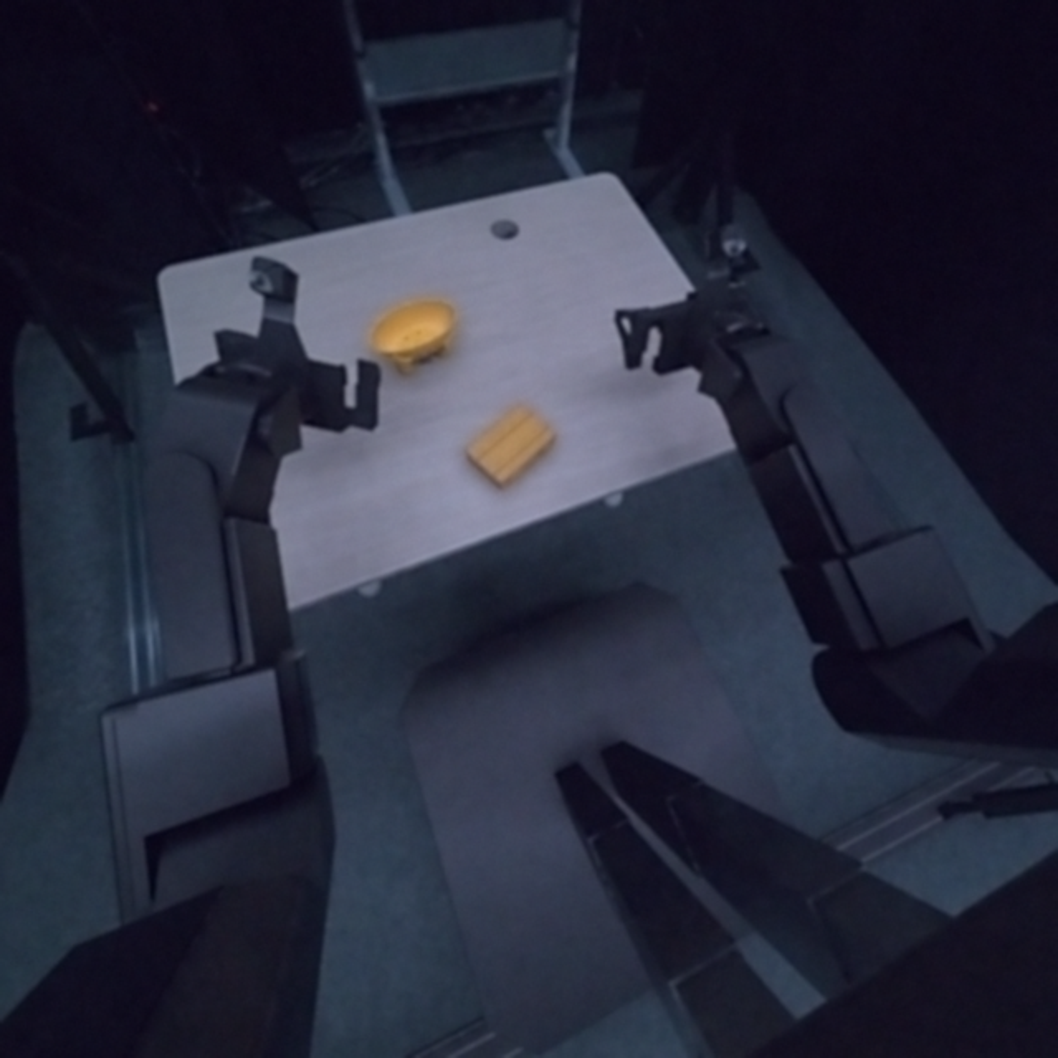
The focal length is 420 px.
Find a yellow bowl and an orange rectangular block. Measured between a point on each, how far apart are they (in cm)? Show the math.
Yellow bowl: pixel (407, 329), depth ~ 61.1 cm
Orange rectangular block: pixel (521, 430), depth ~ 56.1 cm
Difference in the image plane ~ 22.9 cm
Depth difference = 61.1 - 56.1 = 5.0 cm
Straight-line distance = sqrt(difference in the image plane**2 + depth difference**2) = sqrt(22.9**2 + 5.0**2) = 23.4 cm
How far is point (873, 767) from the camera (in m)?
1.040
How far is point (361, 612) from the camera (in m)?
1.101
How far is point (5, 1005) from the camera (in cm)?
81.6
